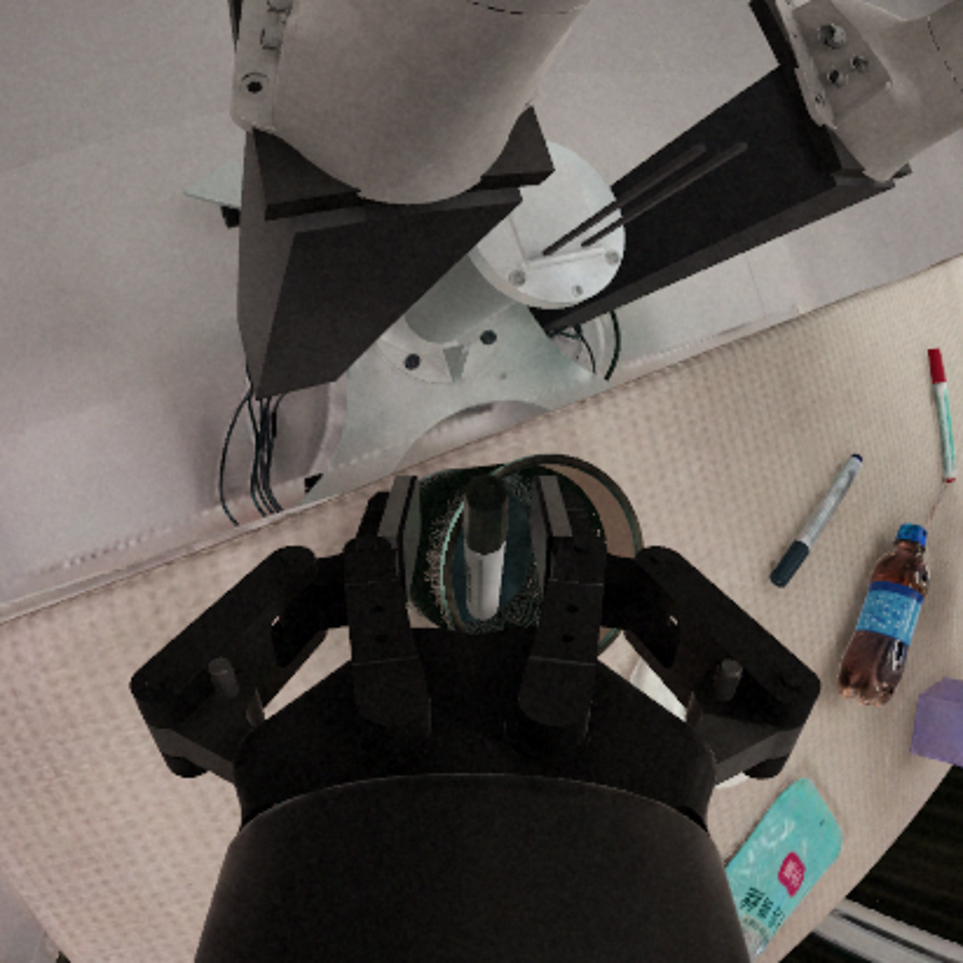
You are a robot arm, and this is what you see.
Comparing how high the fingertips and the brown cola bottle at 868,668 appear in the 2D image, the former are higher.
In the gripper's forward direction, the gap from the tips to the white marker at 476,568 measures 35 millimetres.
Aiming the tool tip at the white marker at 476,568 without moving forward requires 0 millimetres right and 46 millimetres down.
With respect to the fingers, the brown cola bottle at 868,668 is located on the right.
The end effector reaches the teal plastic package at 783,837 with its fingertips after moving 248 millimetres right, 365 millimetres down and 63 millimetres forward.
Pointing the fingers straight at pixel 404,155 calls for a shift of 35 millimetres left and 109 millimetres up.
